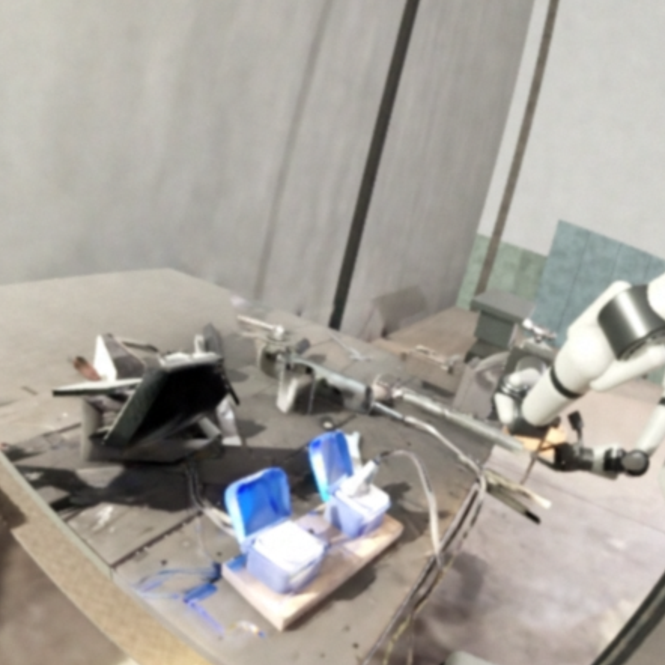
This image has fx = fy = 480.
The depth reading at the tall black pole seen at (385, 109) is 2043 millimeters.
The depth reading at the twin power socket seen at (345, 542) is 503 millimeters.
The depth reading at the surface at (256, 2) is 1668 millimeters.
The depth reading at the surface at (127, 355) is 581 millimeters.
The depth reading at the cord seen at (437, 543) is 531 millimeters.
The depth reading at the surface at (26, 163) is 1140 millimeters.
